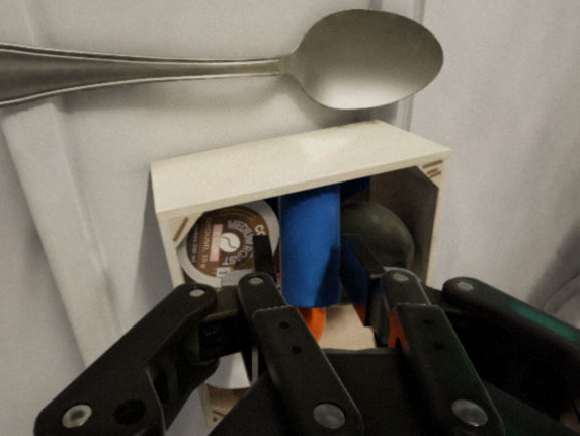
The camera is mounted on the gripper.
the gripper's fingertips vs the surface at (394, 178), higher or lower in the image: lower
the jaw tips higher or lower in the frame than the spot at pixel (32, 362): higher
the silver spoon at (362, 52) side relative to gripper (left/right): right
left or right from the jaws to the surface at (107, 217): left
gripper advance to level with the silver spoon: 61 millimeters
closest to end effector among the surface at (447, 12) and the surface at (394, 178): the surface at (394, 178)
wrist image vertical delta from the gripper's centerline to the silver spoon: up: 87 millimeters
